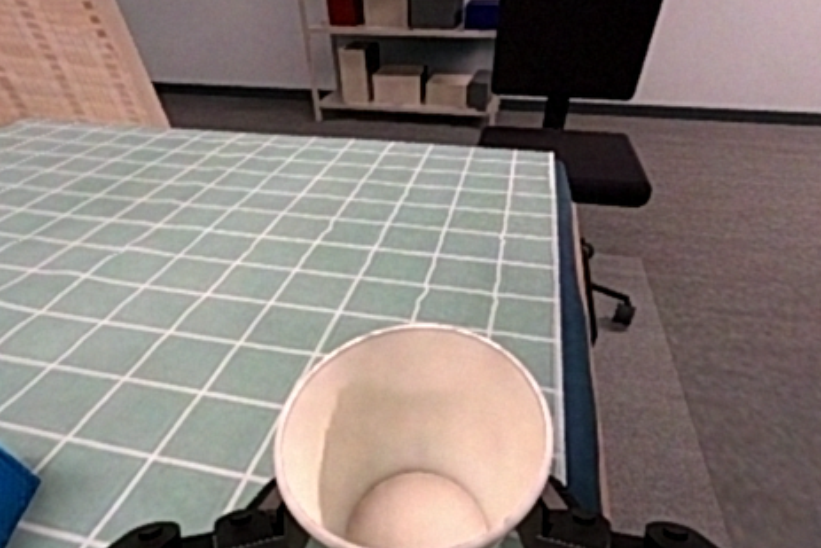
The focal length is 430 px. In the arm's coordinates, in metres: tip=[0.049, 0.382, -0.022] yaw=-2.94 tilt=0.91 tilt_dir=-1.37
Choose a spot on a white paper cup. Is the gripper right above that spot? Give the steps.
White paper cup: pixel (408, 486)
Going straight down, the gripper lands at: (415, 524)
Error right in the image ≈ -0.003 m
Error up in the image ≈ 0.016 m
Image right, in the arm's axes = (cos(yaw), sin(yaw)) = (cos(-2.94), sin(-2.94)) = (-0.980, -0.200)
Image up, in the arm's axes = (-sin(yaw), cos(yaw)) = (0.200, -0.980)
Move = error right × image right + error up × image up = -0.003 × (-0.980, -0.200) + 0.016 × (0.200, -0.980) = (0.006, -0.015) m
Target = tip + move = (0.049, 0.382) + (0.006, -0.015) = (0.055, 0.367) m
Distance to move = √(0.006² + (-0.015)²) = 0.016 m
Lined up (within 0.02 m)? 0.016 < 0.02, so yes
